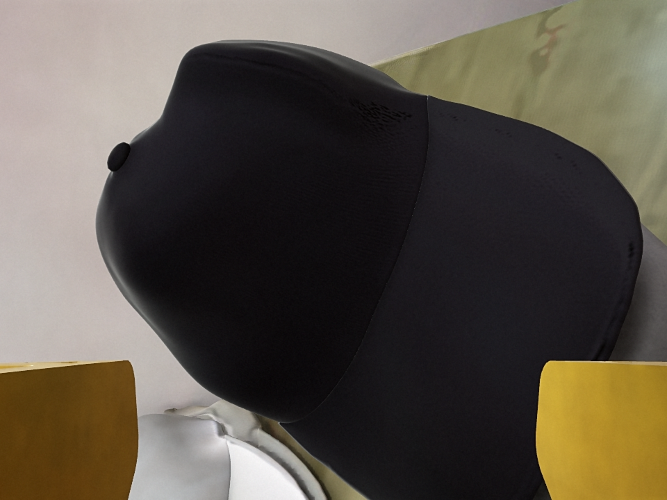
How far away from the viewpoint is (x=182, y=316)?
0.850 feet

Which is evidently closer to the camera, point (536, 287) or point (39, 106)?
point (536, 287)

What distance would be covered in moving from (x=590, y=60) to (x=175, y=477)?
0.40 metres

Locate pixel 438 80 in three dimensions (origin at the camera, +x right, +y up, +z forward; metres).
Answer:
(0.086, 0.141, 0.502)

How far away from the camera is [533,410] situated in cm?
17.7

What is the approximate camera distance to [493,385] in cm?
19.0

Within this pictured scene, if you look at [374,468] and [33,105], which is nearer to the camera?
[374,468]

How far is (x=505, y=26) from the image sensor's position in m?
0.46

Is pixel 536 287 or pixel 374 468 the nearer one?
pixel 536 287

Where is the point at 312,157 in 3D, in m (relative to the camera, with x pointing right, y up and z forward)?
(-0.009, 0.038, 0.245)

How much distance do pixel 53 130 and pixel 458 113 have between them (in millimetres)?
391

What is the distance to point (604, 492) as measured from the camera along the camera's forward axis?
65 mm

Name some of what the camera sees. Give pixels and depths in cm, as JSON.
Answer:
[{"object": "black baseball cap", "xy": [322, 173], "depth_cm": 24.3}]

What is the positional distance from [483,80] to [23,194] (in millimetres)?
387

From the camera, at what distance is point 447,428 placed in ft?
0.67

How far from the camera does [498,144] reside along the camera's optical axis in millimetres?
228

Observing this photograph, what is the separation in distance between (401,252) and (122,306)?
39.6cm

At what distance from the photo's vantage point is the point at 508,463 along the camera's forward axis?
0.596 feet
